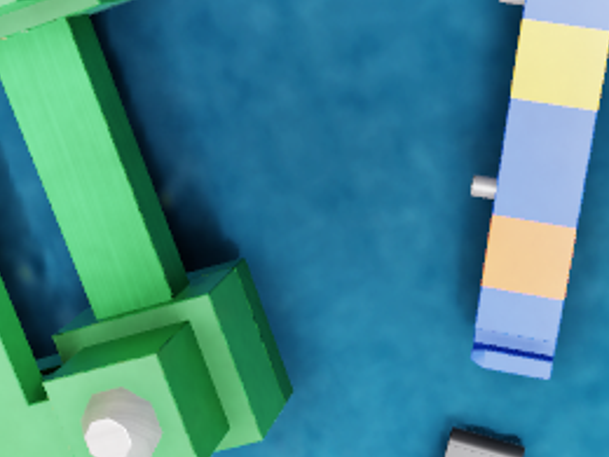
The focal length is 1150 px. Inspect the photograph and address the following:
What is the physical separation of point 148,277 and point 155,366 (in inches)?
1.21

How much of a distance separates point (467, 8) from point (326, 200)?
6.1 cm

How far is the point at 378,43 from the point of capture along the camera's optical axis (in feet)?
0.930

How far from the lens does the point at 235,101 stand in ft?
0.975

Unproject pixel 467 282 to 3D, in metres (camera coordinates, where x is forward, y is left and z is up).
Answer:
(0.295, -0.042, -0.014)

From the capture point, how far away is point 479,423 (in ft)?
0.999

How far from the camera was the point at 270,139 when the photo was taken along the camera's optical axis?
0.976 feet

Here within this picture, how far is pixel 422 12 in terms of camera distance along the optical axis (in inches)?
10.97

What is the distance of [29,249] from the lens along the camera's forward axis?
324mm

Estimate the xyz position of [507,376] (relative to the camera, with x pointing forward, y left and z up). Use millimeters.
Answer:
(299, -53, -39)

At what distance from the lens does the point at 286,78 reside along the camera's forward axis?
29.2cm

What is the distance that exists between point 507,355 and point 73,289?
123 mm

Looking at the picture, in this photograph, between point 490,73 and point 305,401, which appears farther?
point 305,401

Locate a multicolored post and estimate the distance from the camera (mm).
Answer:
(563, 118), 257 mm

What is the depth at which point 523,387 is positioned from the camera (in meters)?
0.299

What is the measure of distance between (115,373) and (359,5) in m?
0.106
